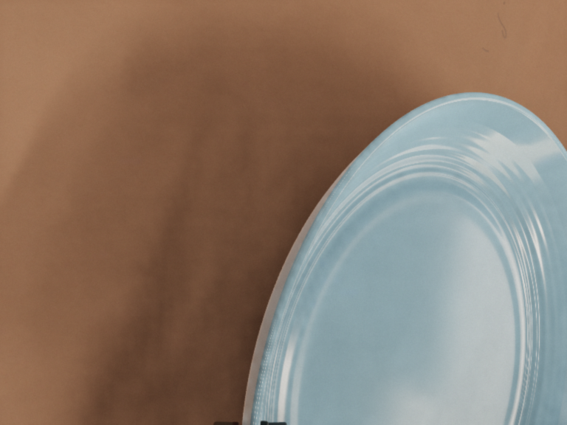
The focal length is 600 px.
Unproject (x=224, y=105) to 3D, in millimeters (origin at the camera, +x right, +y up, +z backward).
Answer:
(-20, 37, -209)

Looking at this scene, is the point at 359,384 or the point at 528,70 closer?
the point at 359,384

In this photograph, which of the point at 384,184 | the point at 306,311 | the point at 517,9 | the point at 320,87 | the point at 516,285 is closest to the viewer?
the point at 306,311

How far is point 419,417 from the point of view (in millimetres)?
215

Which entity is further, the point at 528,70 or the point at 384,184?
the point at 528,70

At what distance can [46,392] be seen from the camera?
184mm

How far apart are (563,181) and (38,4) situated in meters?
0.202

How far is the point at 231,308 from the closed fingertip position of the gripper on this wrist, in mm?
67

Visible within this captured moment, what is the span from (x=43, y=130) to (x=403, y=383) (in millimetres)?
144

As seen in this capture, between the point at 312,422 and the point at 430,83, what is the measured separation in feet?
0.497

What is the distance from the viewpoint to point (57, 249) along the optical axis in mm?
183

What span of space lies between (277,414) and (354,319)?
0.127 ft

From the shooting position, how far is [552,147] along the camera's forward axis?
22.8 cm

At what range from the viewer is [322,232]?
178 mm

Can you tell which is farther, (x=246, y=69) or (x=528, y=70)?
(x=528, y=70)

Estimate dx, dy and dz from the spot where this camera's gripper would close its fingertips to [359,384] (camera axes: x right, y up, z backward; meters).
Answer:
(0.032, 0.010, -0.037)

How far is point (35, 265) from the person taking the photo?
0.591ft

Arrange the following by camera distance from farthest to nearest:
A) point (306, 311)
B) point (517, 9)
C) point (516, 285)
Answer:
point (517, 9) > point (516, 285) > point (306, 311)

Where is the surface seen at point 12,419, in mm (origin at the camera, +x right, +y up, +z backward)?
(-81, -62, -179)

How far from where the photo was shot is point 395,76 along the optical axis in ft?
0.814

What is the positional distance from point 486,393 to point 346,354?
0.088 m

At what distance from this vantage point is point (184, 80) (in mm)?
201

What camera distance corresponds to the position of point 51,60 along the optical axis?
179mm

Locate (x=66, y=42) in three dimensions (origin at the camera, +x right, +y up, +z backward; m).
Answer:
(-0.065, 0.051, -0.181)

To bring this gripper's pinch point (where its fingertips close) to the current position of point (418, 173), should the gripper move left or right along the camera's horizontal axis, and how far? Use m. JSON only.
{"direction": "right", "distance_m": 0.055}

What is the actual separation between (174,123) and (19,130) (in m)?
0.048
